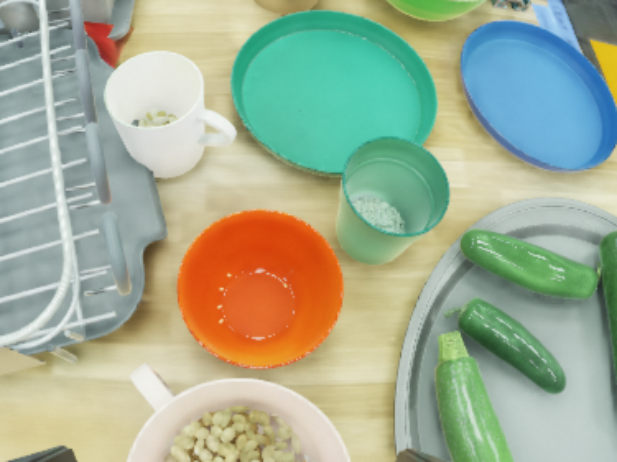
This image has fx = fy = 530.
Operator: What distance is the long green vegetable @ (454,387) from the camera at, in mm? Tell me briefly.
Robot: About 343 mm.
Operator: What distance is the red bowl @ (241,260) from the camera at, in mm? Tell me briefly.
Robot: About 389 mm.
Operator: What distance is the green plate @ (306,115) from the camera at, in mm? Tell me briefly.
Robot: About 455 mm.
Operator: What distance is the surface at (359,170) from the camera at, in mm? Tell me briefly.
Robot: About 380 mm.
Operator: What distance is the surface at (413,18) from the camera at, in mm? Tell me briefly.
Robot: About 524 mm.
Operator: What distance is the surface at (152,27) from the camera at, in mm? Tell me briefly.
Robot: About 483 mm.
